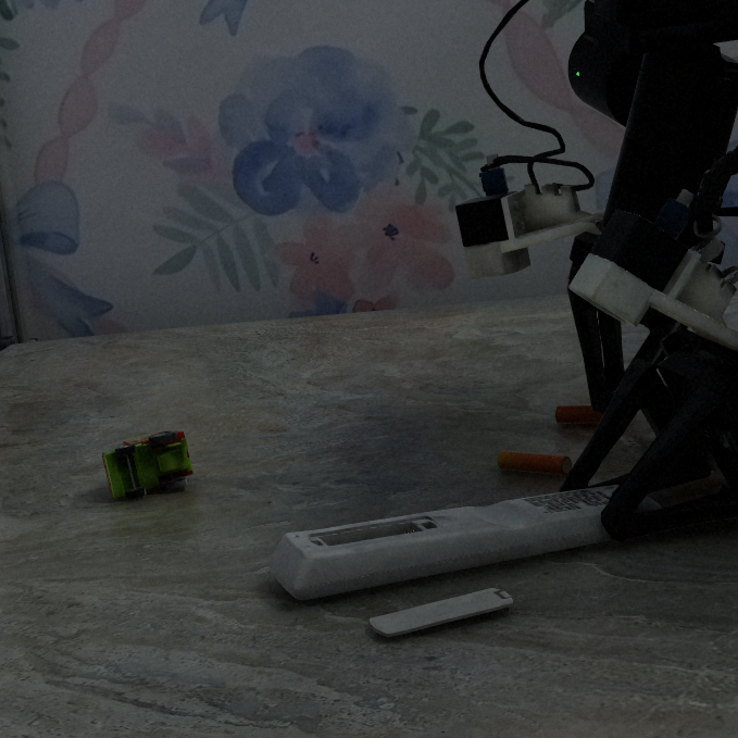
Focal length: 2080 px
<question>I need to know: is the orange battery seen at <529, 463> nearer the camera than the white remote control seen at <362, 549> is?</question>
<answer>no</answer>
<question>I need to know: is the spot at pixel <22, 550> nearer the camera than the spot at pixel <495, 369> is?</question>
<answer>yes</answer>
<question>I need to know: is the spot at pixel <23, 584> nearer the camera than the spot at pixel <566, 439> is?</question>
<answer>yes</answer>
<question>distance camera the spot at pixel <360, 472>
Tell me briefly.</question>
<answer>About 117.1 centimetres from the camera.</answer>
